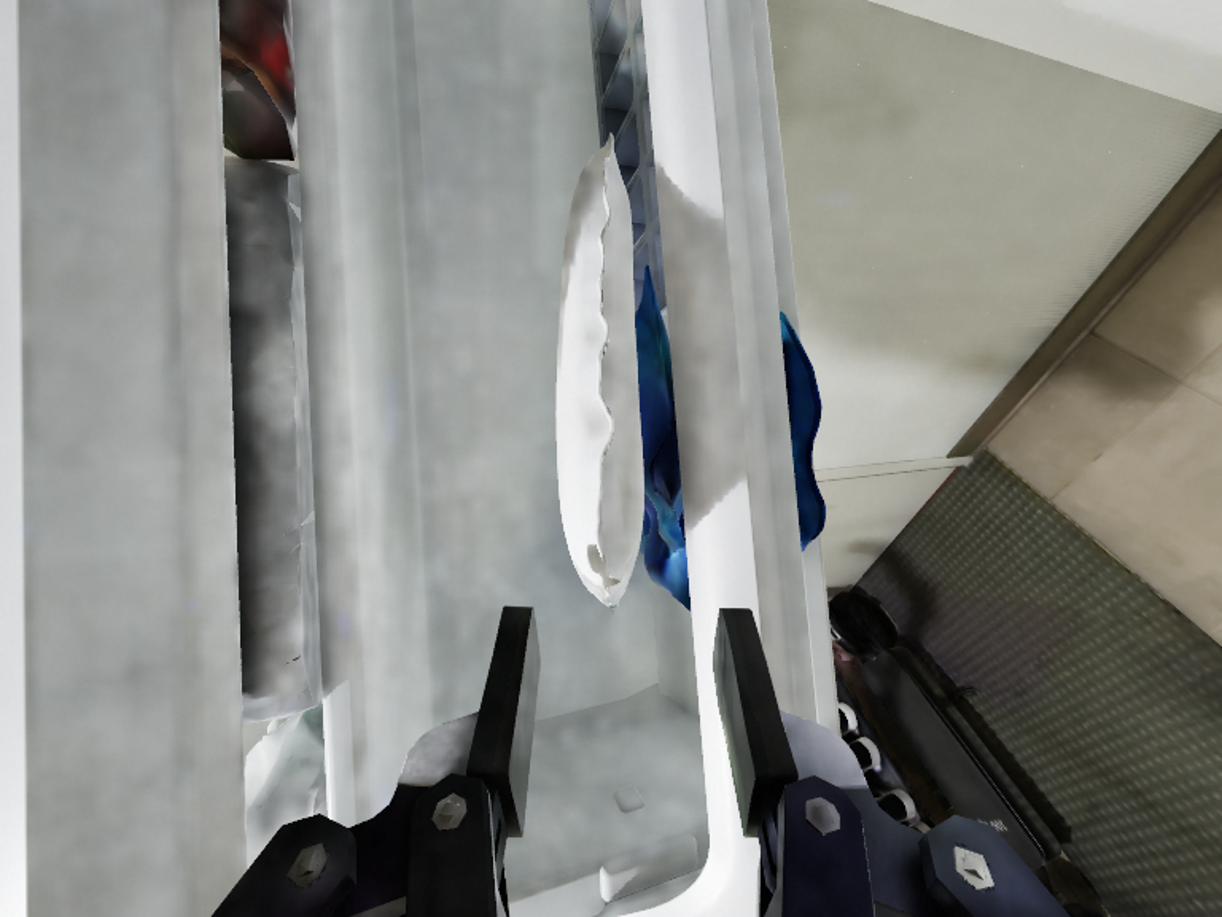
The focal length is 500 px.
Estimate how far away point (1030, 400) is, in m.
1.244
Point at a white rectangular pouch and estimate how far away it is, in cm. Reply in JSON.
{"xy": [584, 438], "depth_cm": 13.0}
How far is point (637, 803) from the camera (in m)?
0.226
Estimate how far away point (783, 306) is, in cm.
21.3
